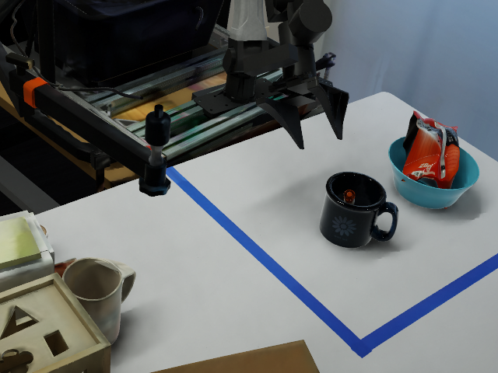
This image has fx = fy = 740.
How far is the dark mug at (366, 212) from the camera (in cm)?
124.6
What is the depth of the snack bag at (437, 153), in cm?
136.7
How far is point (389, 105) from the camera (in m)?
1.692
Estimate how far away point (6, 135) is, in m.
2.463
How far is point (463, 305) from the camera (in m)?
1.208
